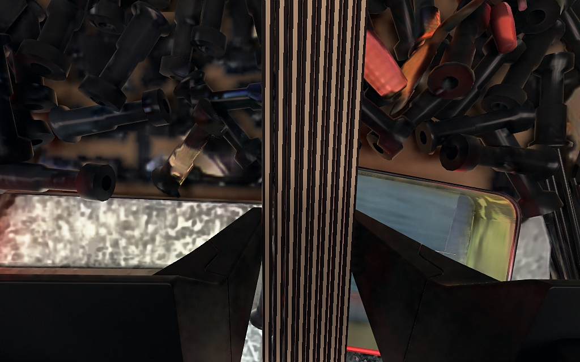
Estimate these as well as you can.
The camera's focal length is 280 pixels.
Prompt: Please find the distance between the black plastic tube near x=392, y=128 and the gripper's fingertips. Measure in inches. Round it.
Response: 4

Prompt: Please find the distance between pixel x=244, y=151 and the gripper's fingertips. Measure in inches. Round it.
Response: 4

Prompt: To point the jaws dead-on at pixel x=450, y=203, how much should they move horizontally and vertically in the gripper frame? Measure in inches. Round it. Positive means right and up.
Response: [4, -1]

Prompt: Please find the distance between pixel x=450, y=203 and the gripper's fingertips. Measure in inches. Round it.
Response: 5

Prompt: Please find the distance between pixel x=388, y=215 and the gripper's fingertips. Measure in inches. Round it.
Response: 4

